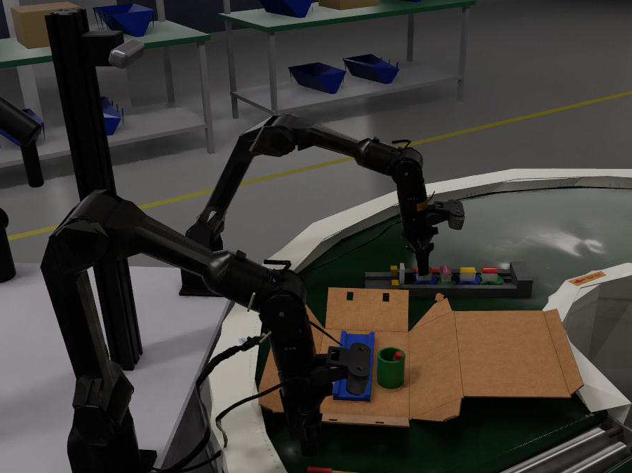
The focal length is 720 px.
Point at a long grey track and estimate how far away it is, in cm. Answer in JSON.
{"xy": [518, 274], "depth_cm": 147.5}
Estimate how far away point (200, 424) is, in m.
1.595
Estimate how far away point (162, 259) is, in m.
0.876
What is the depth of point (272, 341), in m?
0.927
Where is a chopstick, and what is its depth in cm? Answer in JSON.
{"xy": [325, 471], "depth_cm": 104.0}
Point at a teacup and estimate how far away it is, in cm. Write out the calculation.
Position in the image: (395, 371)
Edge pixels: (391, 347), (391, 388)
Span in the image = 388 - 347 = 41 px
Actual span ≈ 7.1 cm
Distance from the camera = focal length * actual span / span in the image = 720 * 7.1 / 41 = 124.7 cm
